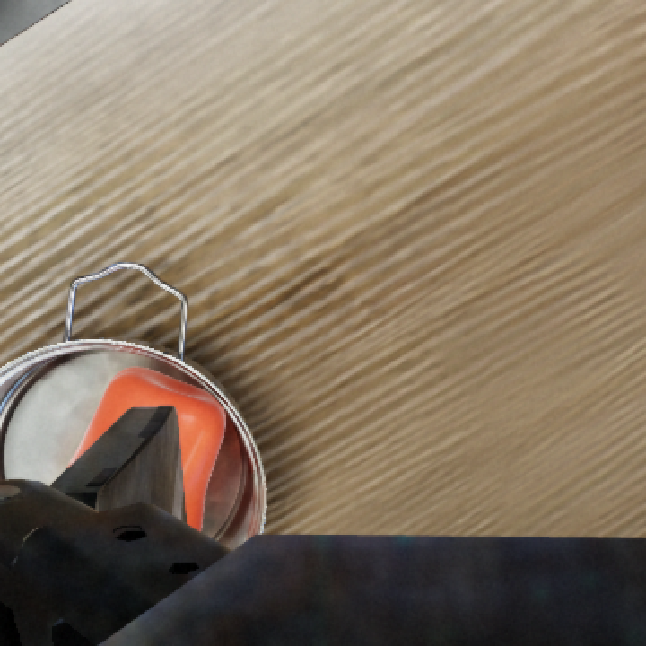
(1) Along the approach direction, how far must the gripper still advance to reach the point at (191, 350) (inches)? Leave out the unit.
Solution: 9.7
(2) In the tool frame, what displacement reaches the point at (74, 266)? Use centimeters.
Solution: 13.9 left / 1.4 down / 24.4 forward
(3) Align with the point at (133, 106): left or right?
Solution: left
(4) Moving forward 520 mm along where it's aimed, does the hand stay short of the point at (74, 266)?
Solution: No
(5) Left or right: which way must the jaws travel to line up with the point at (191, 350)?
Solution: left
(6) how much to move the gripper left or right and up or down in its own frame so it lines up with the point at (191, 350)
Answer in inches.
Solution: 4.1 left / 1.7 down
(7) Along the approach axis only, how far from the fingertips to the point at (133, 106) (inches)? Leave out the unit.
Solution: 9.6
